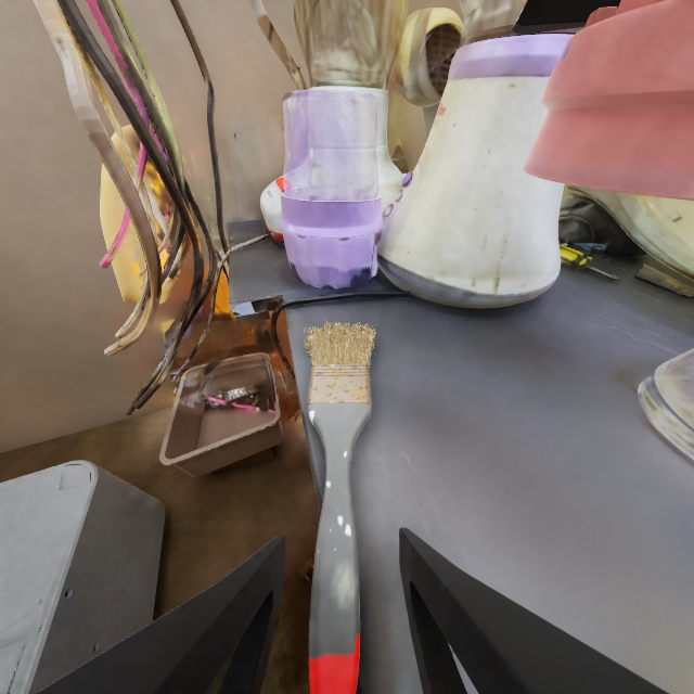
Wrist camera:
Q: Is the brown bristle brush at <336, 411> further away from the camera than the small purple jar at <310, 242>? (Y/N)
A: N
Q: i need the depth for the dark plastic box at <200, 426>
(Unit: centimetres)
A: 54.1 cm
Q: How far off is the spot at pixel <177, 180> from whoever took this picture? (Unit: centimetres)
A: 29.8 cm
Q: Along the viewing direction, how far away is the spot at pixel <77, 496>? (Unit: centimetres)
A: 32.0 cm
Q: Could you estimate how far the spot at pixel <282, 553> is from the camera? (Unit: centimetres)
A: 8.3 cm
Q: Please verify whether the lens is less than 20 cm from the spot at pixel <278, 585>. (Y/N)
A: Y
